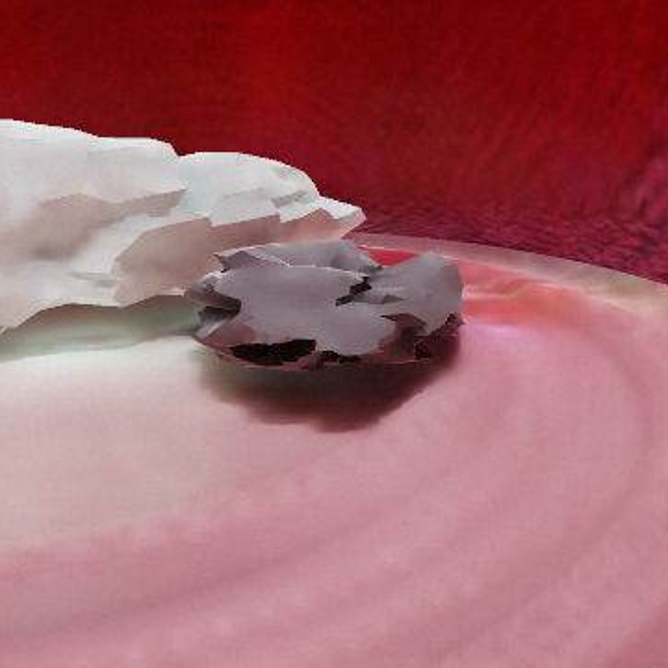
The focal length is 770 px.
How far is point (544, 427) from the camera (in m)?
0.091
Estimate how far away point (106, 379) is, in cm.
11.3
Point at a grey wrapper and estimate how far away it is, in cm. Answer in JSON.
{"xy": [318, 323], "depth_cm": 9.5}
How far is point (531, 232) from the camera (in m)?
0.184
